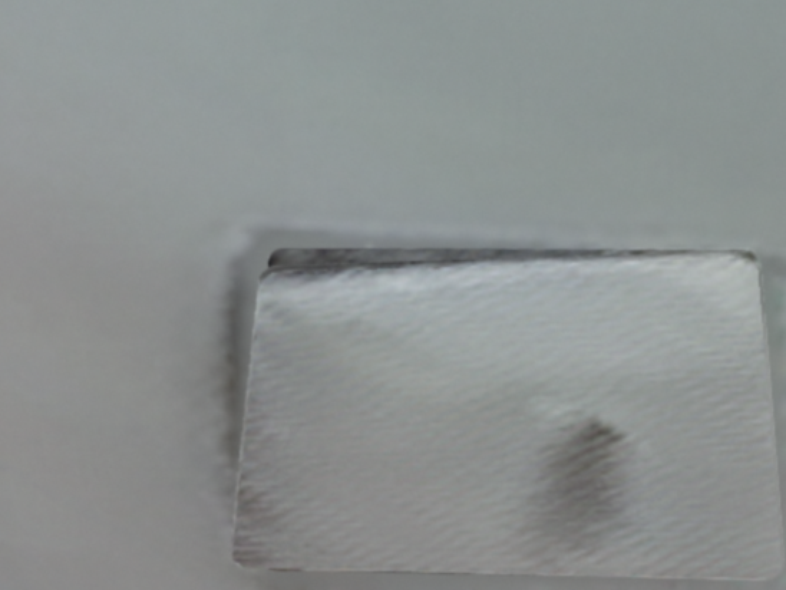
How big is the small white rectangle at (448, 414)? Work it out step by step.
True span ≈ 11.3 cm
Opposite edges: (244, 414), (772, 414)
Span in the image = 772 − 244 = 528 px
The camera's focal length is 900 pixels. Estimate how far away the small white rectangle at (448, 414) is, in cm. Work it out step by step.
Distance = focal length × true span ÷ span in the image = 900 × 11.3 ÷ 528 = 19.3 cm
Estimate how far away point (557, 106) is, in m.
0.176
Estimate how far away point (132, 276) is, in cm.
19.4
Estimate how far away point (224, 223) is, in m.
0.189
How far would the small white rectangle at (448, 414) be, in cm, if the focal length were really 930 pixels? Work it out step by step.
Distance = focal length × true span ÷ span in the image = 930 × 11.3 ÷ 528 = 19.9 cm
